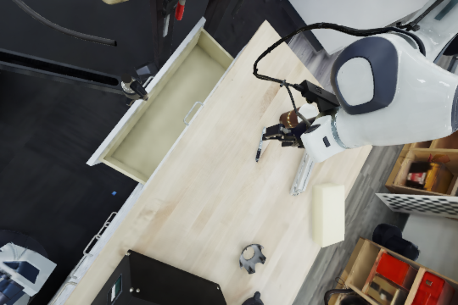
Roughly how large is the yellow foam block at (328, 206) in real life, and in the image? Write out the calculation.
Actual span ~ 26.8 cm
Edge pixels: (328, 183), (328, 245)
Span in pixels = 245 - 183 = 62 px
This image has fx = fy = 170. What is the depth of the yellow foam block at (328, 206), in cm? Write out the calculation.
Distance = focal length * actual span / span in pixels = 170 * 26.8 / 62 = 73.5 cm
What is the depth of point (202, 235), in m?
0.572
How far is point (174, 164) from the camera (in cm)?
52.5
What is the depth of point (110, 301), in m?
0.408
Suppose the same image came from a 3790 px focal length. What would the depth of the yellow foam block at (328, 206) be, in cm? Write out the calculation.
Distance = focal length * actual span / span in pixels = 3790 * 26.8 / 62 = 1638.3 cm
